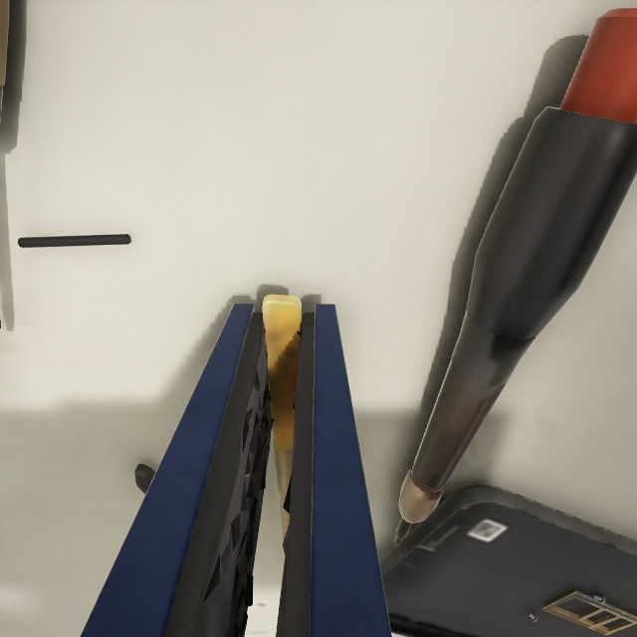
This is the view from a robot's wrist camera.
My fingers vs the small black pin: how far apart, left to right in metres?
Just about 0.047 metres left.
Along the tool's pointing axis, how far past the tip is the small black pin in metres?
Still 0.010 metres.
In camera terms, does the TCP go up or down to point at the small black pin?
Go up to aim at the small black pin.
